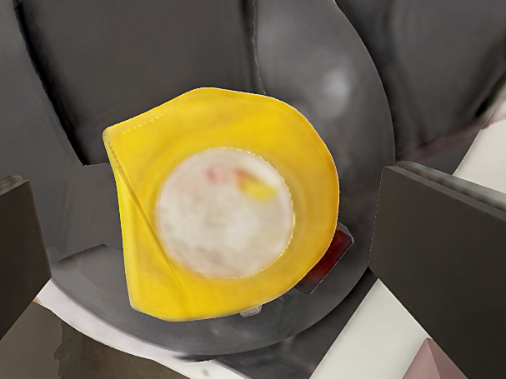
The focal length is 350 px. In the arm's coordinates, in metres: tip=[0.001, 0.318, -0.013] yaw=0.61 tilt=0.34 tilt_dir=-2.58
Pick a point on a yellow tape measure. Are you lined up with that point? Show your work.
Yellow tape measure: pixel (249, 234)
Spot straight below the gripper: (237, 193)
Gap right in the picture ≈ 0.004 m
Gap up in the picture ≈ -0.015 m
Picture right, in the arm's axes = (cos(yaw), sin(yaw)) = (cos(0.61), sin(0.61)) = (0.820, 0.573)
Picture up, in the arm's axes = (-sin(yaw), cos(yaw)) = (-0.573, 0.820)
Move = gap right * picture right + gap up * picture up = 0.004 * (0.820, 0.573) + (-0.015) * (-0.573, 0.820) = (0.012, -0.010) m
Goal = tip + move = (0.001, 0.318) + (0.012, -0.010) = (0.013, 0.308) m
Length of the move = sqrt(0.012^2 + (-0.010)^2) = 0.016 m
Lined up (within 0.02 m)? 0.016 < 0.02, so yes
